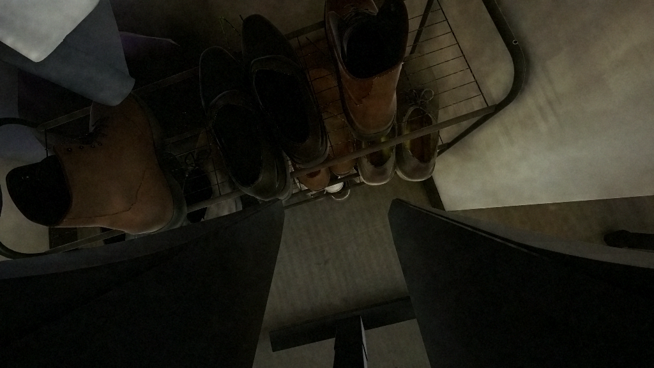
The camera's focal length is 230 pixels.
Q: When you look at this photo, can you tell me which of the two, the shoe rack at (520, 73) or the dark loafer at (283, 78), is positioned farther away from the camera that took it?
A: the dark loafer
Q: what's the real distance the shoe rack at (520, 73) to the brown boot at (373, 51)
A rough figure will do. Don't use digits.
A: twenty-two centimetres
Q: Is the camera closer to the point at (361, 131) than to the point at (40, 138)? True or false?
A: true
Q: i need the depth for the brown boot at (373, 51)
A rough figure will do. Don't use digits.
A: thirty-nine centimetres
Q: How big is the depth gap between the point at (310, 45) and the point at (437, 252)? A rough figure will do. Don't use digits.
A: seventy-five centimetres
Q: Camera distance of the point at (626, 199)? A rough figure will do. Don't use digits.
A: eighty-two centimetres
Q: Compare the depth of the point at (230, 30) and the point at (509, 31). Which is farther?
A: the point at (230, 30)
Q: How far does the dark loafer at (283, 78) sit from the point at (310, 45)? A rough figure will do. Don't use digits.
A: forty-nine centimetres
